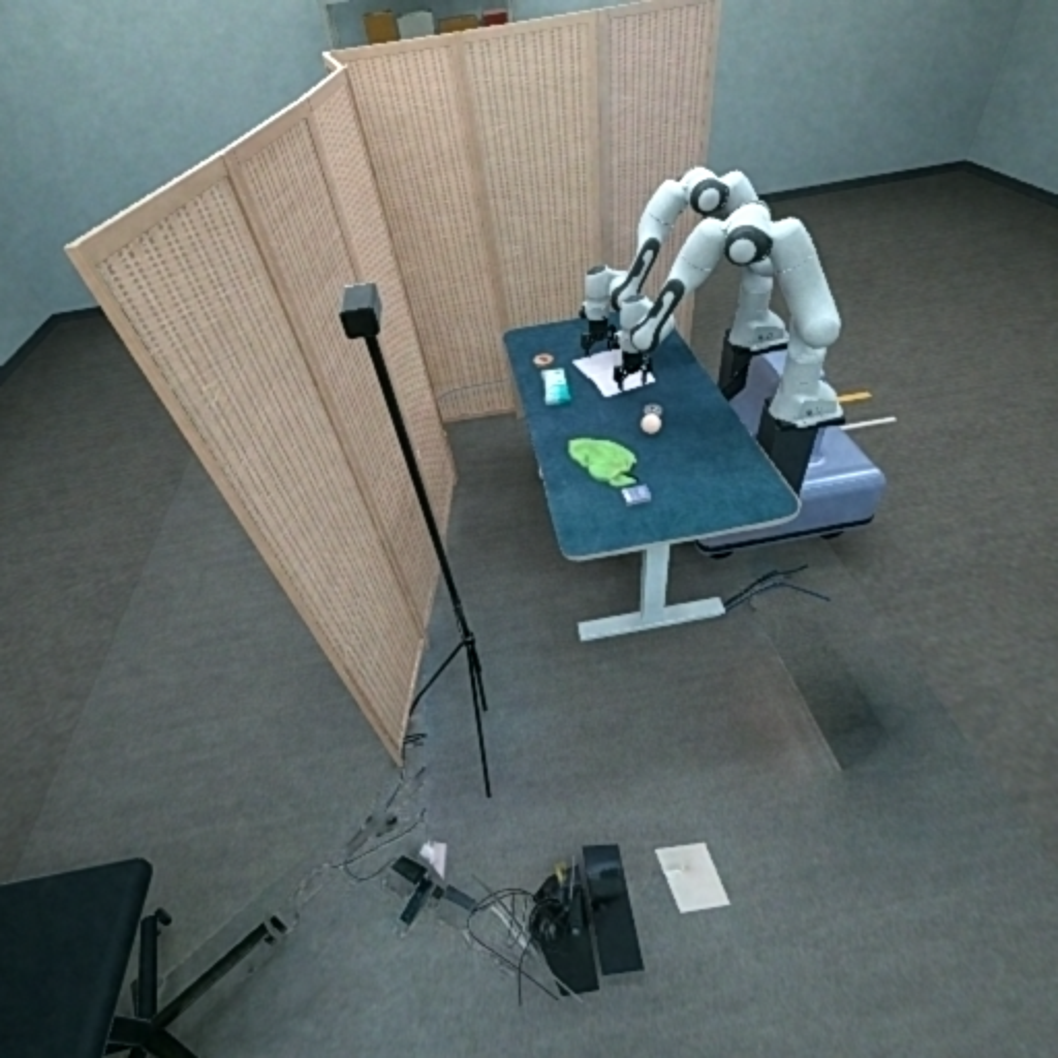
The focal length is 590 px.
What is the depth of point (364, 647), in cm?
174.4
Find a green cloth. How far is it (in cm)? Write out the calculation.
Pixel: (614, 465)
Opposite edges: (568, 447), (630, 471)
Size in the image = sqrt((630 - 568)**2 + (471 - 447)**2) = 66 px
Actual size ~ 22.8 cm
Depth = focal length * actual size / size in the image = 590 * 22.8 / 66 = 203.8 cm
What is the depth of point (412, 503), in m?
2.230
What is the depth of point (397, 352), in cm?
216.0
